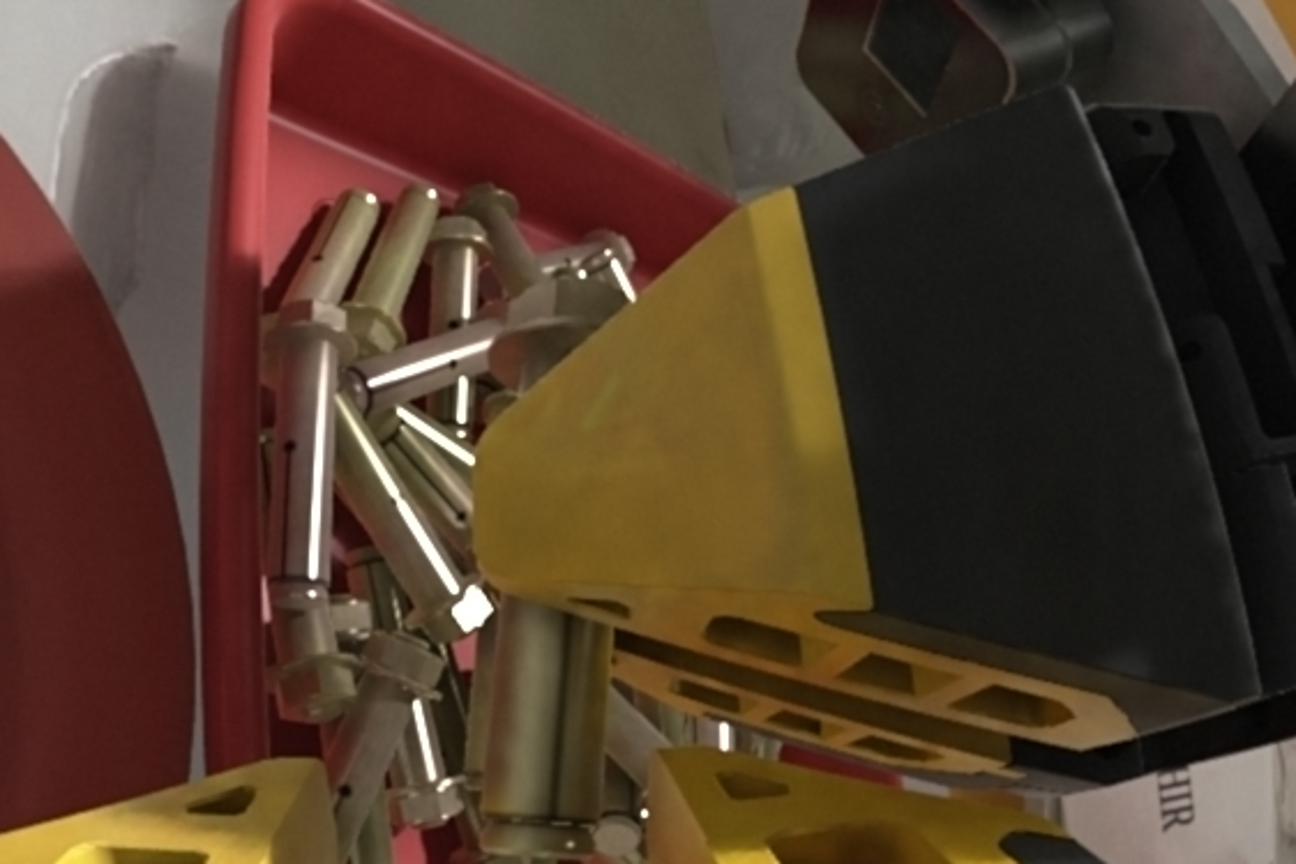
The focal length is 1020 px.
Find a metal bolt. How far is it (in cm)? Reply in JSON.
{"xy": [561, 678], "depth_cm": 9.0}
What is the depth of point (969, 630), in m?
0.065
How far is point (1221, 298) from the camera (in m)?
0.088
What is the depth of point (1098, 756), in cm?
9.7
